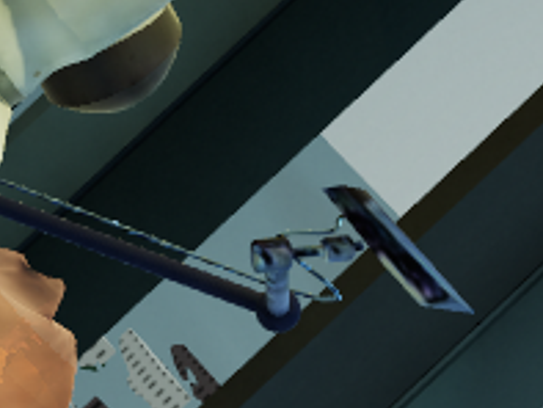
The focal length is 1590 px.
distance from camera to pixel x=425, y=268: 159cm
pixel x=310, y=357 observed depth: 211cm
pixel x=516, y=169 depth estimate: 214cm
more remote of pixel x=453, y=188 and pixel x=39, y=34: Pixel x=453, y=188
